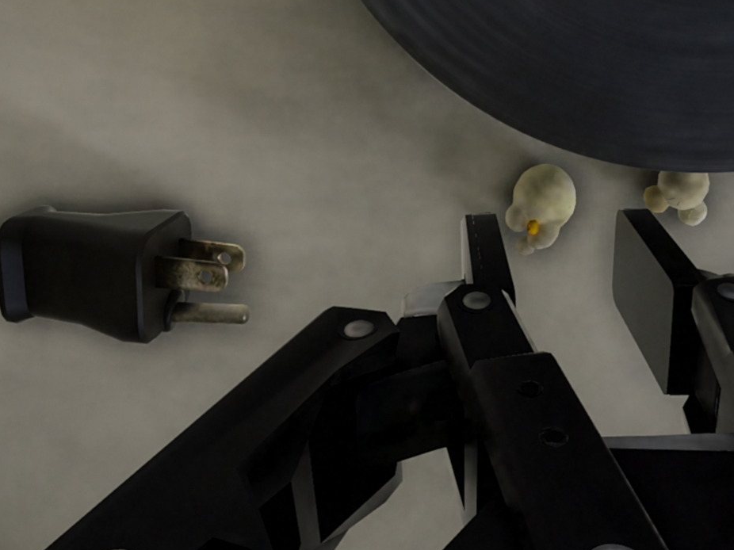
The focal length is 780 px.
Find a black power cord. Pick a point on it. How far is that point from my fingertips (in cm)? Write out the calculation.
Where the fingertips would meet: at (551, 252), depth ~ 17.0 cm
Black power cord: at (85, 283), depth ~ 17.2 cm
Forward = object depth - fingertip depth = 17.2 - 17.0 = 0.2 cm
Right of the fingertips ~ -10.2 cm
Down from the fingertips ~ 0.7 cm
Straight-line distance = sqrt(forward**2 + right**2 + down**2) = sqrt(0.2**2 + (-10.2)**2 + 0.7**2) = 10.2 cm
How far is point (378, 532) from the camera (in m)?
0.21
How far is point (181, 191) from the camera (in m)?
0.19
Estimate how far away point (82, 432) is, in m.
0.20
